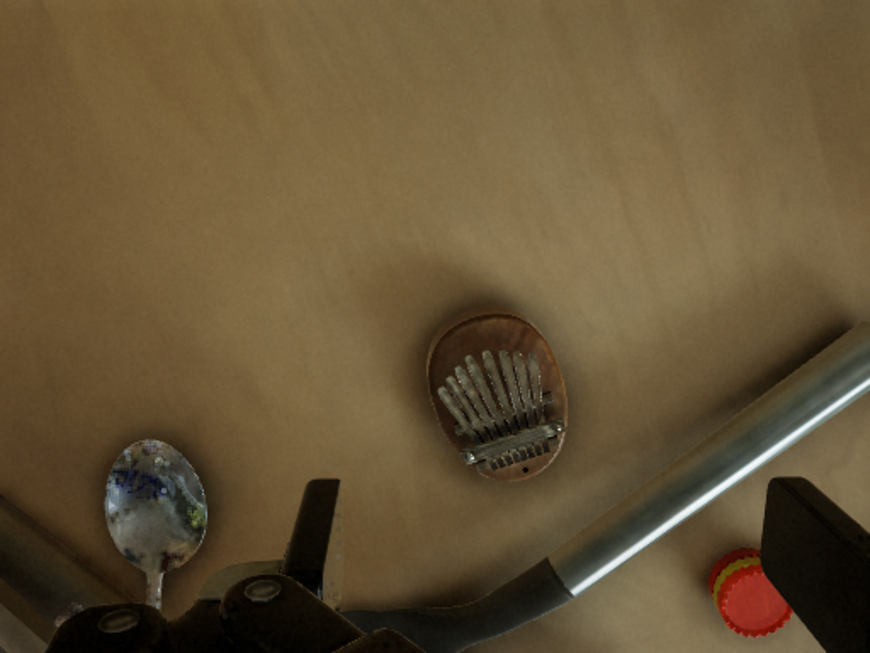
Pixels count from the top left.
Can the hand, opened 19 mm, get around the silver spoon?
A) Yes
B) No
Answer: B)
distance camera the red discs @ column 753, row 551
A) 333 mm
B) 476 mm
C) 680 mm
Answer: A)
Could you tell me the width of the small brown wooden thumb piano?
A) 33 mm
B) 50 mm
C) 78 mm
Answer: B)
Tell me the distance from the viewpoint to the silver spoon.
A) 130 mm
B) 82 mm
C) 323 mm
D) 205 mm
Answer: C)
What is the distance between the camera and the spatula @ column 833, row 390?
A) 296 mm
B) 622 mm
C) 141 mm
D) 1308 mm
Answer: A)
